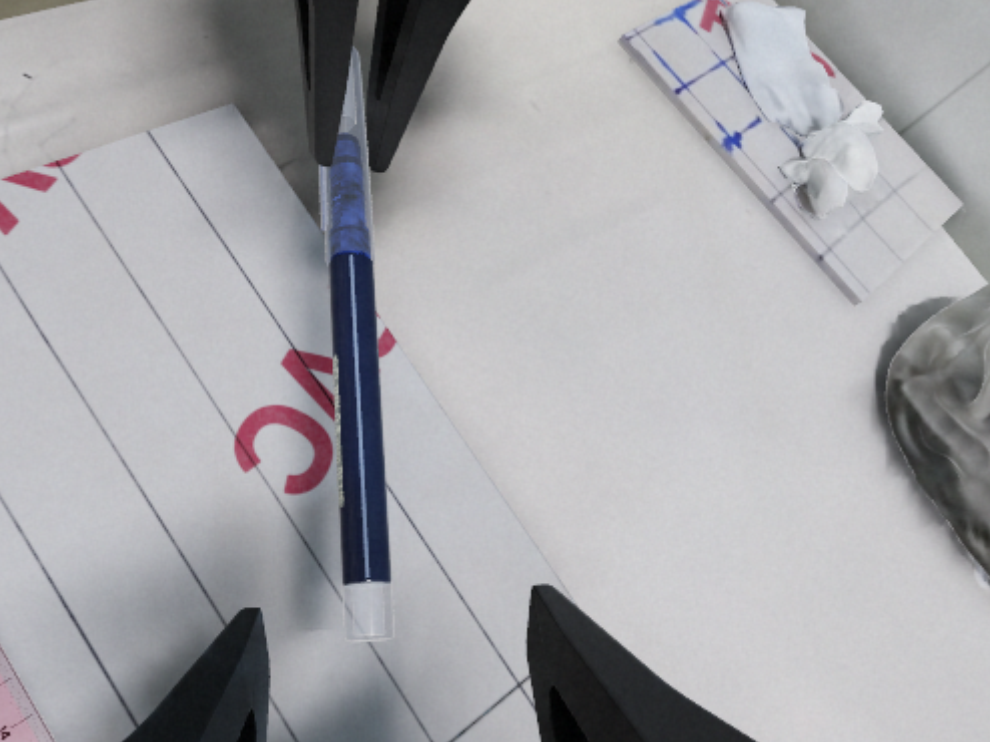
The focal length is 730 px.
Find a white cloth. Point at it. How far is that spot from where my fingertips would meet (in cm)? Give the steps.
Where the fingertips would meet: pixel (396, 628), depth ≈ 11.4 cm
White cloth: pixel (780, 29), depth ≈ 32.8 cm
Forward = object depth - fingertip depth = 32.8 - 11.4 = 21.4 cm
Right of the fingertips ≈ 17.6 cm
Down from the fingertips ≈ -21.5 cm
Total distance = √(forward² + right² + down²) = √(21.4² + 17.6² + (-21.5)²) = 35.1 cm
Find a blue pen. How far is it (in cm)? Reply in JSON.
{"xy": [361, 584], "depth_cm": 13.7}
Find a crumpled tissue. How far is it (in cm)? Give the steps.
Location: (848, 149)
Edges: (821, 129), (862, 192)
Span in the image = √((862 - 821)² + (192 - 129)²) = 75 px
Real span ≈ 3.2 cm
Depth = focal length × real span / span in the image = 730 × 3.2 / 75 = 31.1 cm
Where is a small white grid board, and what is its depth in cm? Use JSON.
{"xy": [902, 195], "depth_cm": 33.1}
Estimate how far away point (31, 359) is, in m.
0.199
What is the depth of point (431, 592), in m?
0.209
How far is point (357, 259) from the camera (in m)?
0.159
